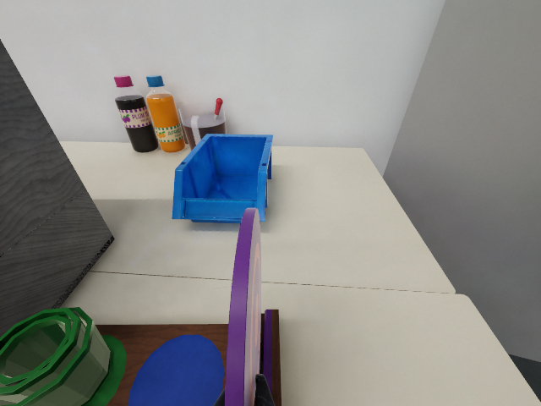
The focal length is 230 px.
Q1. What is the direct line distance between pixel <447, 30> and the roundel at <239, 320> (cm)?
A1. 60.4 cm

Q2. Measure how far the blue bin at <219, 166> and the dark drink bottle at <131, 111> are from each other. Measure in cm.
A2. 23.7 cm

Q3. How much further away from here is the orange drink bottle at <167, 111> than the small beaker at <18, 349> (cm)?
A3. 33.7 cm

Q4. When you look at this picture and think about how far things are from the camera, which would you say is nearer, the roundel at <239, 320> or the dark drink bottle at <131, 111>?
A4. The roundel

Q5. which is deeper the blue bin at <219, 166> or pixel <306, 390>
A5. The blue bin at <219, 166>

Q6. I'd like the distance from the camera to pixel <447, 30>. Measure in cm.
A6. 42.0 cm

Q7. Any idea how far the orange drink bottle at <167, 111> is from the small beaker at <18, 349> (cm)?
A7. 44.9 cm

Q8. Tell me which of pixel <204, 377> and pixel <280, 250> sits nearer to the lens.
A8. Pixel <204, 377>

